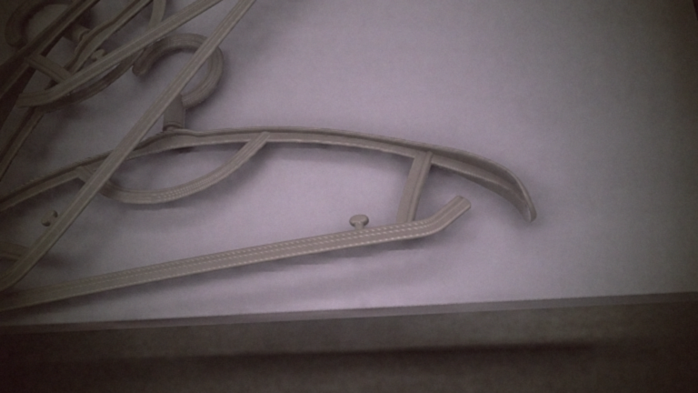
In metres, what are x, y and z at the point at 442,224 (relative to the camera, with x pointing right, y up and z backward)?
(0.049, -0.014, -0.403)

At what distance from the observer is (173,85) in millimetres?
468

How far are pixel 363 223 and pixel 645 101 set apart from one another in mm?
177

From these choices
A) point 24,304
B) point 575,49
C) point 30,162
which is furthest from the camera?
point 30,162

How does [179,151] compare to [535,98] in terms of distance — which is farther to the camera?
[179,151]

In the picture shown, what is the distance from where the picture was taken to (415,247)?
1.406 feet

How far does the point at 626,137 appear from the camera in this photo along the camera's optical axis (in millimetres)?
432

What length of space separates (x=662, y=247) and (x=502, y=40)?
0.523 feet

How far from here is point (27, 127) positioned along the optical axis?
1.618ft

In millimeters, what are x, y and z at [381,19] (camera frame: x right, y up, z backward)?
(21, 115, -502)

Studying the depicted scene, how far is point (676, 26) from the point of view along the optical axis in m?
0.455

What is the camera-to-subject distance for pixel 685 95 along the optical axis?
1.428 ft

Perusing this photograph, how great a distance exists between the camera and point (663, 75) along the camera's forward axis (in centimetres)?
44.4

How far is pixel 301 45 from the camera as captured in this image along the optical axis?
0.506 m

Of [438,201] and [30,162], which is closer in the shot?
[438,201]

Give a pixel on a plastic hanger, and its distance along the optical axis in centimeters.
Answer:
(436, 156), 43.5 centimeters

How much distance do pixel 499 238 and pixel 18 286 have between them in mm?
289

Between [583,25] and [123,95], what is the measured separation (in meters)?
0.301
